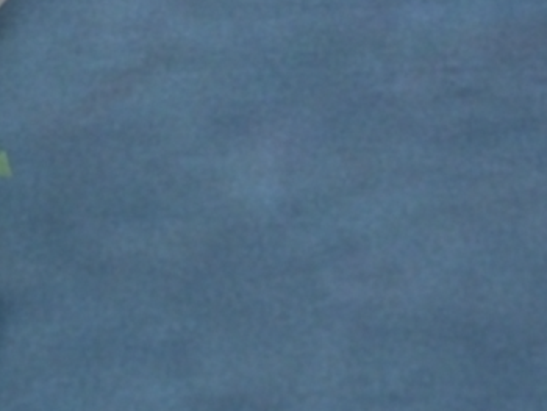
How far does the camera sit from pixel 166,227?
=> 33.0 cm
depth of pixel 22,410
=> 31.0 cm
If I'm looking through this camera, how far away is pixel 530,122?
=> 33.6 cm
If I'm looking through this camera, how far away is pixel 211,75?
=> 35.1 cm
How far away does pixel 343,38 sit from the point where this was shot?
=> 35.4 cm
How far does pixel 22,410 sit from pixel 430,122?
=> 12.0 cm
